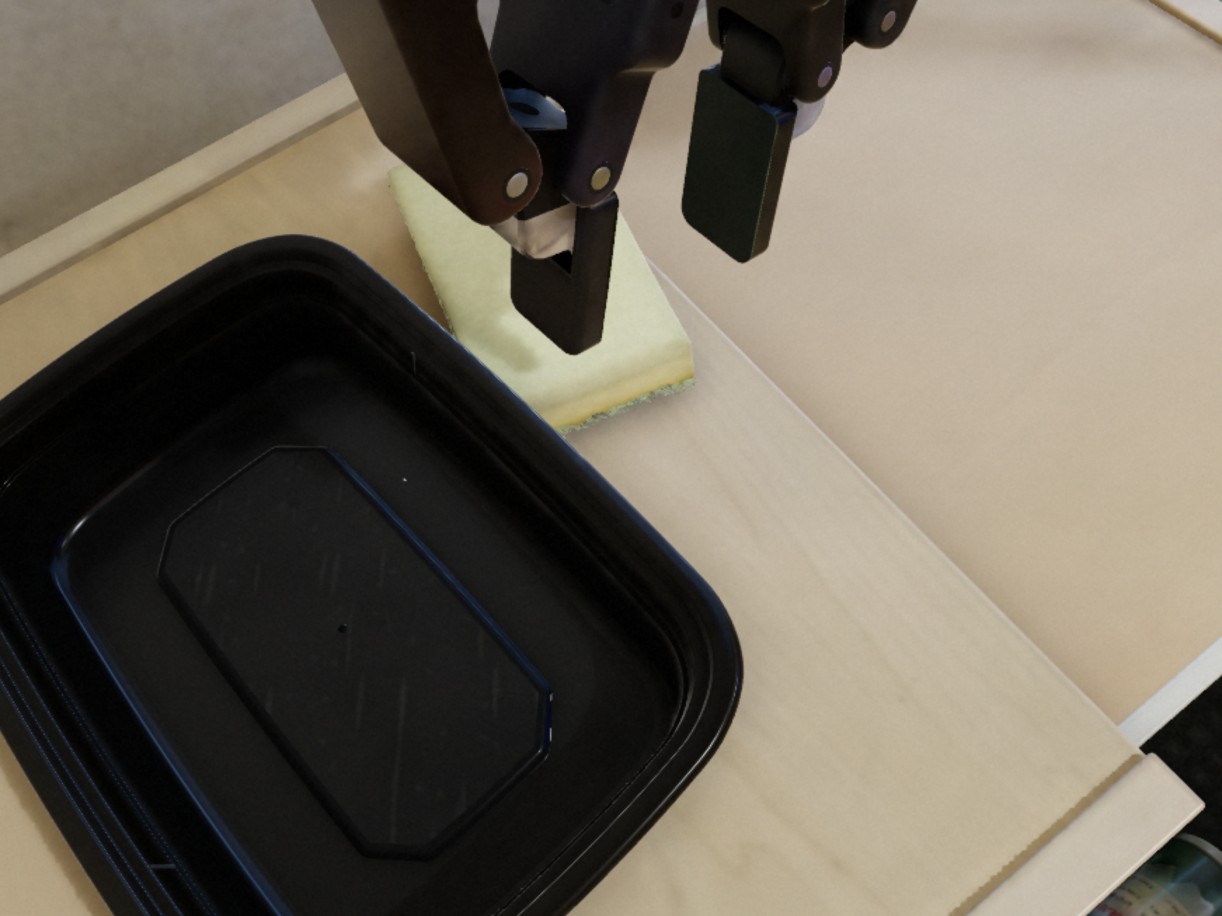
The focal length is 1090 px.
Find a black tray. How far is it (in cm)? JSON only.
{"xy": [333, 550], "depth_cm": 32.9}
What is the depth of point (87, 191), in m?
0.511
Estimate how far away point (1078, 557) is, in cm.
35.1
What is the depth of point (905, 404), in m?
0.386
